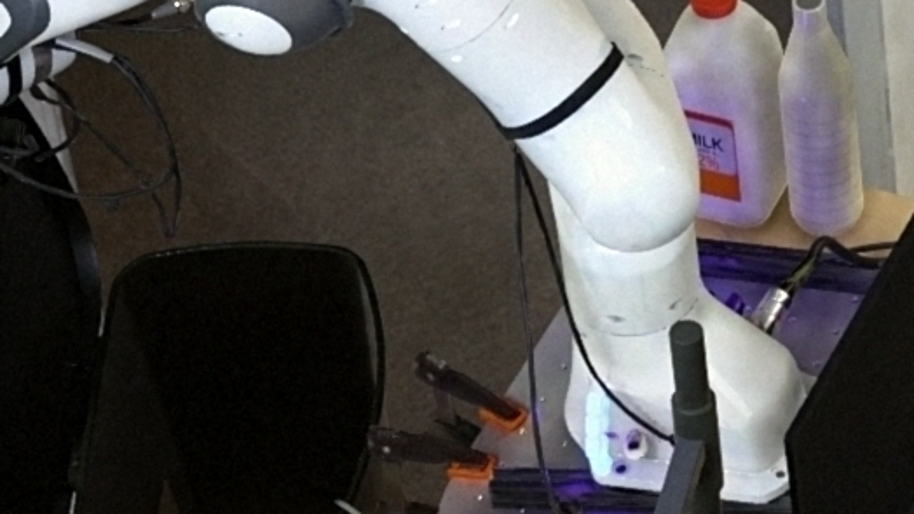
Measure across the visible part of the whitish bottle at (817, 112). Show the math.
Actual span ≈ 6.4 cm
Opposite edges: (781, 116), (856, 109)
Span in the image = √((856 - 781)² + (116 - 109)²) = 75 px
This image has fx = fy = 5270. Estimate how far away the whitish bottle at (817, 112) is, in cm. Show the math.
Depth = focal length × actual span / span in the image = 5270 × 6.4 / 75 = 449.7 cm
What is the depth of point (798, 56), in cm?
445.5
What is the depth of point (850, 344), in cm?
409.6
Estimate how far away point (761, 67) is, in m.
4.499
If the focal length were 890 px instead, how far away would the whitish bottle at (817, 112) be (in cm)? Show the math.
Depth = focal length × actual span / span in the image = 890 × 6.4 / 75 = 75.9 cm
